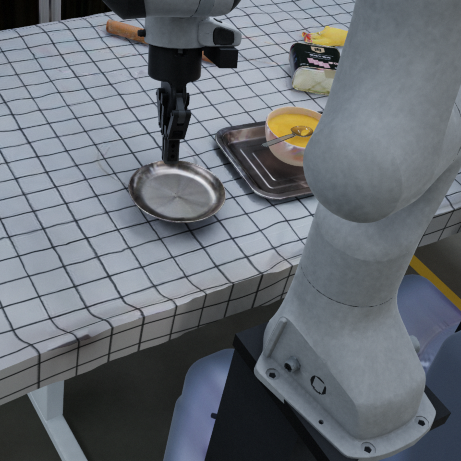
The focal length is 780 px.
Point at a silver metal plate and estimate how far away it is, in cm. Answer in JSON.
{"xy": [153, 186], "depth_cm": 111.7}
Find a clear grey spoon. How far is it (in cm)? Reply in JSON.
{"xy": [296, 131], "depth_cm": 123.5}
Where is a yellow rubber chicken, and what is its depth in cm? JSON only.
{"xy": [328, 35], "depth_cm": 154.9}
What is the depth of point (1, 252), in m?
1.02
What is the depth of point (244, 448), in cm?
103.8
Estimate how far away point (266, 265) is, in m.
1.07
